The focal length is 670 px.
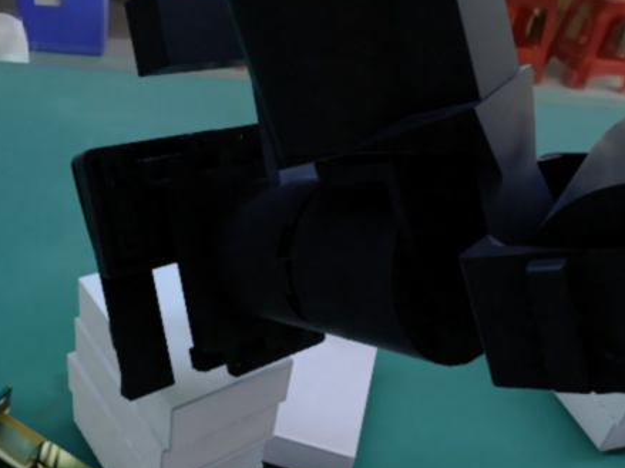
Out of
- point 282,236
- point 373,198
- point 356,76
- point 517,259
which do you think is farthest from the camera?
point 282,236

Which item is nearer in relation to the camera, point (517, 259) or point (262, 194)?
point (517, 259)

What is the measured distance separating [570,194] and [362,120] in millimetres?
54

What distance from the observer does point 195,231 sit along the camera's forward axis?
258 millimetres

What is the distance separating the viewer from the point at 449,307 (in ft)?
0.614

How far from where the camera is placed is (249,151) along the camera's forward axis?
0.908 ft

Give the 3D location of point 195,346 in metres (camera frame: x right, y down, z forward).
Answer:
(-0.047, 0.045, 0.269)

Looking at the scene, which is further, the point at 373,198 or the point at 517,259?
the point at 373,198

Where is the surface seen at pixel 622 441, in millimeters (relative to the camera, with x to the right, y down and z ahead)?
(228, 153, 496)

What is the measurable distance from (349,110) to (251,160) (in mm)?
110

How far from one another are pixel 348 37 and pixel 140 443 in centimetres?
26.1

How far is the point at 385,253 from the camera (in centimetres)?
18.2

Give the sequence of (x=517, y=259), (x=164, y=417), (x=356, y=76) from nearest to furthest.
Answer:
(x=517, y=259), (x=356, y=76), (x=164, y=417)

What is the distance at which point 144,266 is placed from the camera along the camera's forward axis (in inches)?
10.39

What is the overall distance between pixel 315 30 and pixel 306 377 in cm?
33.7

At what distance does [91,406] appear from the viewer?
398 millimetres

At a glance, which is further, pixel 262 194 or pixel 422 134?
pixel 262 194

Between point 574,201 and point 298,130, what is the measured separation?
0.074 meters

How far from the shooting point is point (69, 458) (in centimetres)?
38.9

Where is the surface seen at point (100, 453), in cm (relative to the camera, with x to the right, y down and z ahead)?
(-13.1, 13.5, 41.4)

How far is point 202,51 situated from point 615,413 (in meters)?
0.407

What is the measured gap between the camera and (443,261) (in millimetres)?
185

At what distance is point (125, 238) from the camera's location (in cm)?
25.9
